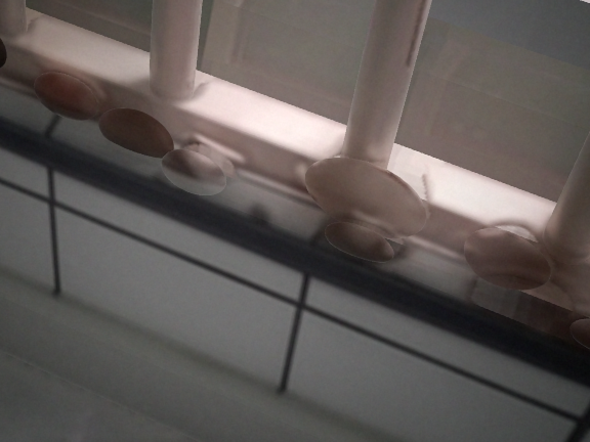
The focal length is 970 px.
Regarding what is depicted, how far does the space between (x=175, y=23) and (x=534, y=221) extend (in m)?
0.190

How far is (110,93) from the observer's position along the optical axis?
492 millimetres

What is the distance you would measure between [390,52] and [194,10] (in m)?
0.098

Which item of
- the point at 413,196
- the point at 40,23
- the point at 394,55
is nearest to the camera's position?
the point at 394,55

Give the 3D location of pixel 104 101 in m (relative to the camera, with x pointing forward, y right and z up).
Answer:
(0.497, -0.098, 0.062)

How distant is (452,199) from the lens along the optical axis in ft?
1.501

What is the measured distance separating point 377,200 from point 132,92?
0.448ft

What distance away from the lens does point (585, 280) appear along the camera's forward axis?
448mm

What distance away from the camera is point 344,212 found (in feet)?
1.522

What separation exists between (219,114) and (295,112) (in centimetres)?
3.9

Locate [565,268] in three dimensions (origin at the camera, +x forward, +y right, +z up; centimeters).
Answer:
(44.8, 12.5, -2.2)

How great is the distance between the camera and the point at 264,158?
1.568 feet

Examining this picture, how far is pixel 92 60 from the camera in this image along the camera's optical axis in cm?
49.5

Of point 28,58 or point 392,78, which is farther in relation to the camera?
point 28,58

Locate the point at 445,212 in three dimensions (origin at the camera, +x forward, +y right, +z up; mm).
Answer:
(455, 70, 4)

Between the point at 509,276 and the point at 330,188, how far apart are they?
9.2cm

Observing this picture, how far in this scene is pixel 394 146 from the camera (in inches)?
18.85

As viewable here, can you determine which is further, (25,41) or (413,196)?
(25,41)

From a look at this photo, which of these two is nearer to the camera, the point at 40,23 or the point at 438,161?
the point at 438,161

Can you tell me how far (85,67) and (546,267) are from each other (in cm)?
24.7

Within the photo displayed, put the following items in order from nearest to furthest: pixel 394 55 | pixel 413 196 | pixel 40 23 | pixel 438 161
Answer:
1. pixel 394 55
2. pixel 413 196
3. pixel 438 161
4. pixel 40 23

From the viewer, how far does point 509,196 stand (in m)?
0.464

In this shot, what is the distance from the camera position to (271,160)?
477 mm
